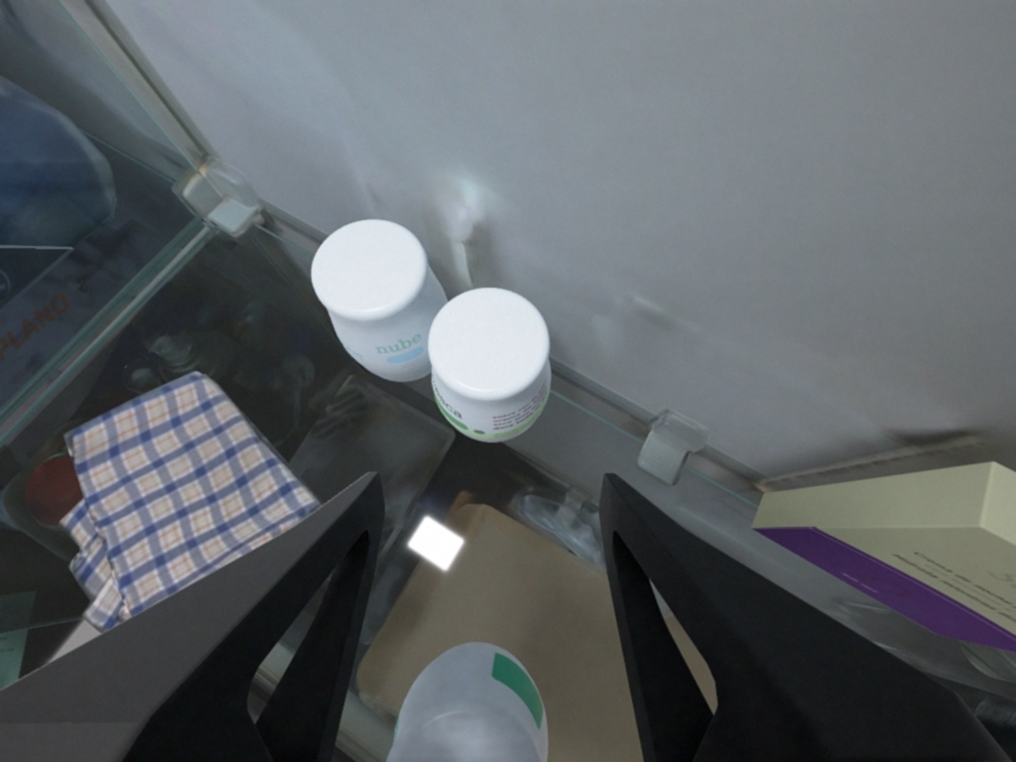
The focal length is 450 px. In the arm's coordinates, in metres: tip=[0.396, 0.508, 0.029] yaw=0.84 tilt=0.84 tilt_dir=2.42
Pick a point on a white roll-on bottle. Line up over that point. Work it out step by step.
White roll-on bottle: pixel (487, 378)
Going straight down, the gripper lands at: (497, 513)
Error right in the image ≈ -0.003 m
Error up in the image ≈ 0.042 m
Image right, in the arm's axes = (cos(yaw), sin(yaw)) = (cos(0.84), sin(0.84)) = (0.667, 0.745)
Image up, in the arm's axes = (-sin(yaw), cos(yaw)) = (-0.745, 0.667)
Move = error right × image right + error up × image up = -0.003 × (0.667, 0.745) + 0.042 × (-0.745, 0.667) = (-0.033, 0.026) m
New position = tip + move = (0.396, 0.508) + (-0.033, 0.026) = (0.363, 0.534) m
Distance to move = √((-0.033)² + 0.026²) = 0.042 m
Lined up to begin with (within 0.02 m)? 0.042 ≥ 0.02, so no
